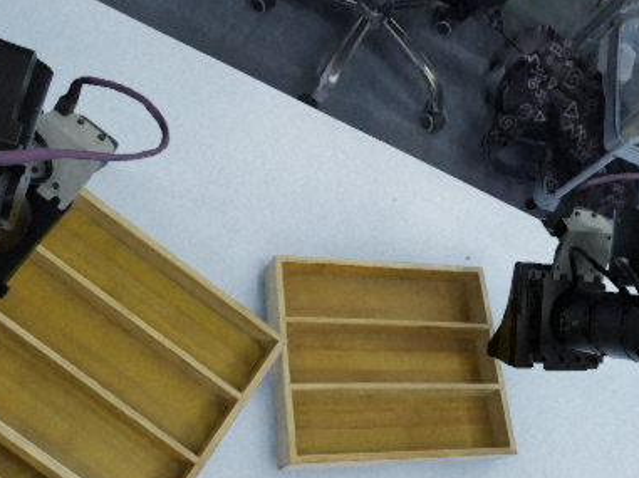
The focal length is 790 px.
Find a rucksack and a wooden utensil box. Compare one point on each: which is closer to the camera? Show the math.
Rucksack: at (567, 113), depth: about 195.1 cm
Wooden utensil box: at (423, 391), depth: about 83.4 cm
Comparison: 83.4 < 195.1
Closer: wooden utensil box
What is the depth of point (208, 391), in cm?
72.5
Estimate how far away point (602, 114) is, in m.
2.000
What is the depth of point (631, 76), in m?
1.960
